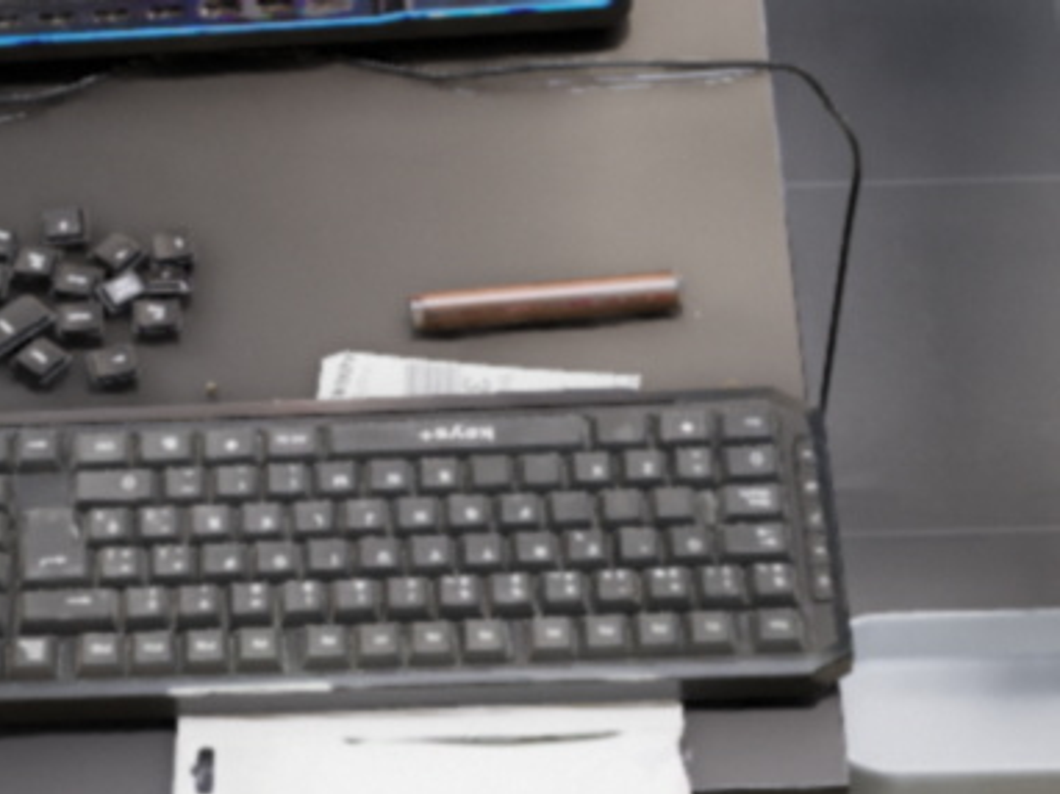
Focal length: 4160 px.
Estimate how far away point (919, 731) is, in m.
1.916
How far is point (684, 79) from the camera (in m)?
1.686
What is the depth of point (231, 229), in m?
1.641
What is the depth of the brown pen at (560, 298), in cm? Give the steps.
True span ≈ 10.5 cm
Endpoints: (411, 312), (684, 288)
Apparent span = √((684 − 411)² + (312 − 288)²) = 274 px
Distance = focal length × true span ÷ apparent span = 4160 × 10.5 ÷ 274 = 159.4 cm
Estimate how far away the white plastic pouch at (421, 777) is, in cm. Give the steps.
True span ≈ 17.9 cm
Endpoints: (174, 786), (683, 769)
Apparent span = √((683 − 174)² + (786 − 769)²) = 509 px
Distance = focal length × true span ÷ apparent span = 4160 × 17.9 ÷ 509 = 146.3 cm
